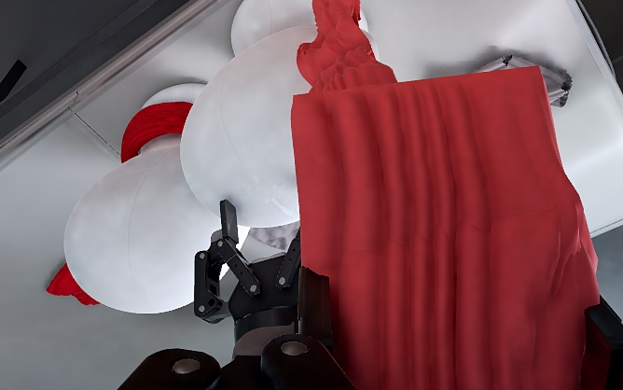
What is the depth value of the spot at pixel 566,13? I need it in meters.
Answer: 0.789m
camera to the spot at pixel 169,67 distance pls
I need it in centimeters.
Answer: 84.4cm
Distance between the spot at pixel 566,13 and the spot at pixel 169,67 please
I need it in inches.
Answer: 18.9in
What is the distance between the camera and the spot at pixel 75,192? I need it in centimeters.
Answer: 97.2cm
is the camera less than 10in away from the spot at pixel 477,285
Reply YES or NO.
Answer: YES
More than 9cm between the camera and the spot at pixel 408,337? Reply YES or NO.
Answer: YES
